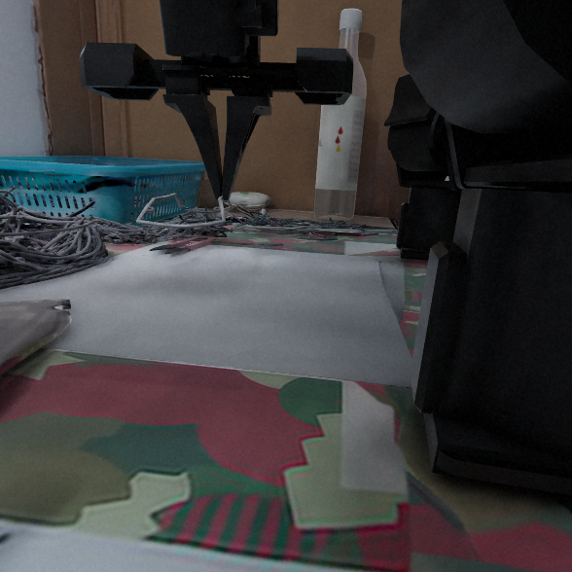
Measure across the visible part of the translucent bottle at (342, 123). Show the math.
True size ≈ 6.1 cm
Edges: (320, 121), (362, 126)
Size in the image = √((362 − 320)² + (126 − 121)²) = 42 px
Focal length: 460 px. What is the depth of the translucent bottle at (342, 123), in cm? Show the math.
Distance from the camera = focal length × true size / size in the image = 460 × 6.1 / 42 = 66.8 cm
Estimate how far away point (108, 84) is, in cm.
31.3
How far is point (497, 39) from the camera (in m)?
0.078
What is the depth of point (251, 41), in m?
0.302
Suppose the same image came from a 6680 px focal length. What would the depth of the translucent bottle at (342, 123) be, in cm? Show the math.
Distance from the camera = focal length × true size / size in the image = 6680 × 6.1 / 42 = 970.2 cm
